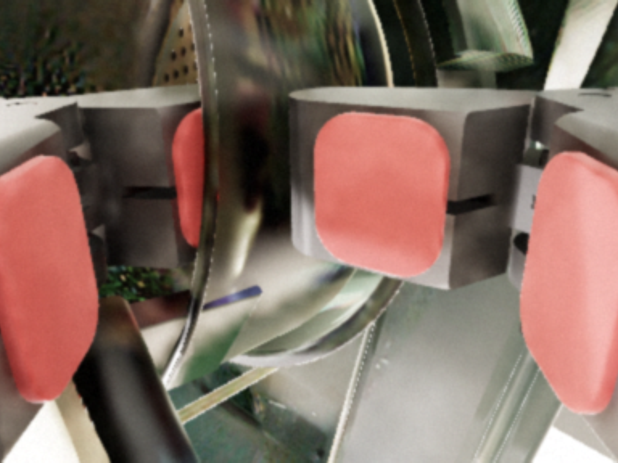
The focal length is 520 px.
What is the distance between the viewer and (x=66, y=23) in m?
0.26

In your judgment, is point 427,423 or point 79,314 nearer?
point 79,314

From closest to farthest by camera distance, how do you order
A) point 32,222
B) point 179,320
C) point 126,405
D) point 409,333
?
point 32,222 < point 126,405 < point 179,320 < point 409,333

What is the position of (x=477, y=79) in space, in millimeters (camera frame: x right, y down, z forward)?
(72, -65, 224)

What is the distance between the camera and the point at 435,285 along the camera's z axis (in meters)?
0.11

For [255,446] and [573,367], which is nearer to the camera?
[573,367]

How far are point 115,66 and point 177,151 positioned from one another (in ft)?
0.66

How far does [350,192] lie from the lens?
0.11 m

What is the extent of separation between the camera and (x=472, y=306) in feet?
0.99

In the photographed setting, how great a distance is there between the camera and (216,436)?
0.63 m

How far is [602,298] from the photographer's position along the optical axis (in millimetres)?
65

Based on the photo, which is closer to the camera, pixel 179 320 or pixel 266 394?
pixel 179 320

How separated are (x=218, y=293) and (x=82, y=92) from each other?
198 mm

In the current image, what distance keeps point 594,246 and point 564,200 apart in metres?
0.01

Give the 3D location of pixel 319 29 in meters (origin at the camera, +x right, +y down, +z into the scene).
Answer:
(0.003, -0.056, 0.144)

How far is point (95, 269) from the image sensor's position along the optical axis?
116 mm

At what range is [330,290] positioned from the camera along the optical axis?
18.7 centimetres

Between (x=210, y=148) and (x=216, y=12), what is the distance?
0.03m

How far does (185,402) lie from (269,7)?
24.46 inches

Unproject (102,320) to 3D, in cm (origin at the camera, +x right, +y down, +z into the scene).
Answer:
(-4.4, 1.9, 10.9)

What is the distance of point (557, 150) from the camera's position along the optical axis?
0.08 m

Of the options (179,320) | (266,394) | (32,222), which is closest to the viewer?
(32,222)

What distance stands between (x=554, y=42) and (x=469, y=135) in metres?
0.18
